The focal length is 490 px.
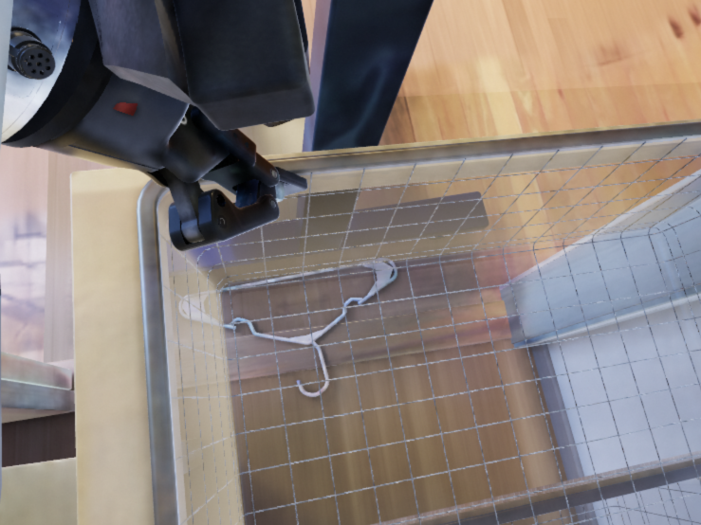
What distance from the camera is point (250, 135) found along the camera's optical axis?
3.533 feet

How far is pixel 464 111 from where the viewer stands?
1176mm

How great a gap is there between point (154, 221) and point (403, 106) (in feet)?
3.161

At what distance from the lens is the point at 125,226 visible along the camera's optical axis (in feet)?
0.945

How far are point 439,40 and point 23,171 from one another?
98.7 centimetres

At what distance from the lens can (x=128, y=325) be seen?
0.896 feet

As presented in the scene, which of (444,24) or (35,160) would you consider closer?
(35,160)

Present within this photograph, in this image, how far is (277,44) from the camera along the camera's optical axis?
0.379 feet

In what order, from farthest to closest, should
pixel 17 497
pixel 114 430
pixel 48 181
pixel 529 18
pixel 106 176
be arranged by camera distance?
pixel 529 18 > pixel 48 181 > pixel 17 497 > pixel 106 176 > pixel 114 430

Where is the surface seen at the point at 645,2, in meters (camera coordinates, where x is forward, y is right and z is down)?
(1.374, 0.823, -0.727)

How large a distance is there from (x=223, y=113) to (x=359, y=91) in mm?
359

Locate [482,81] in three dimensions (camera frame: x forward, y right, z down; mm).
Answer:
(1210, 324, -445)

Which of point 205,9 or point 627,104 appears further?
point 627,104

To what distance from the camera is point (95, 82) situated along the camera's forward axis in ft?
0.495

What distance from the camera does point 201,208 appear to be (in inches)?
8.61

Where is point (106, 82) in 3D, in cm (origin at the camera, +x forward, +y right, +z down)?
(15.6, -7.8, -5.7)

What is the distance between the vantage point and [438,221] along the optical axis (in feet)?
1.363

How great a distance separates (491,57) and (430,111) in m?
0.243

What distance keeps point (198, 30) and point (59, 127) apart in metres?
0.070

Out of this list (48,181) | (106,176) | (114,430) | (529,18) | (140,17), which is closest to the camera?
(140,17)

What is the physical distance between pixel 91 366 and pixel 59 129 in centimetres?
15.3

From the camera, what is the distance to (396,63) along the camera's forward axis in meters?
0.430
